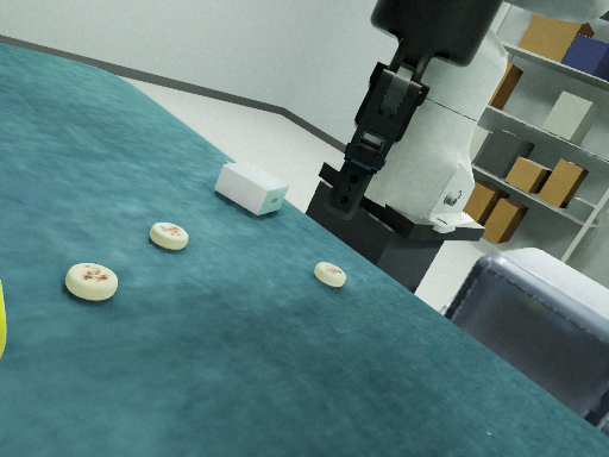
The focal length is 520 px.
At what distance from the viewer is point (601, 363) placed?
1.784 ft

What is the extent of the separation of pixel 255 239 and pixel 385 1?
0.209 meters

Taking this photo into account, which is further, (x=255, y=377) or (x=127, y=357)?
(x=255, y=377)

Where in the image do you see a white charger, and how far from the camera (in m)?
[259,192], 0.482 m

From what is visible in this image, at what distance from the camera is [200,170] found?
0.539 meters

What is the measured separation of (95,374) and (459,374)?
0.823 feet

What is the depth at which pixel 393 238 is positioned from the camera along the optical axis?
0.642 meters

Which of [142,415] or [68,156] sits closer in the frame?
[142,415]

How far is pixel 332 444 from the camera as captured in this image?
0.254m

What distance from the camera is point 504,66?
0.629 m

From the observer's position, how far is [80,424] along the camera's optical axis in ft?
0.674

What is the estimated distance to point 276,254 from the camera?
0.430m

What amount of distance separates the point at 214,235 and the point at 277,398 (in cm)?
17.6

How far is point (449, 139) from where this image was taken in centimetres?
64.1

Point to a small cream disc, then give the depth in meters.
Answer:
(104, 286), 0.278 meters

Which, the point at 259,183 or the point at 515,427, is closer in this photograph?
the point at 515,427

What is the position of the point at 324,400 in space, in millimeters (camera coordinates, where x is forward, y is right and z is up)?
(283, 11, -93)

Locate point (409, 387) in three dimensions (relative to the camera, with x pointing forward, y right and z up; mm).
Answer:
(330, 67, -101)

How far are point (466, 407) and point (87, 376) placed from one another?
0.763 ft
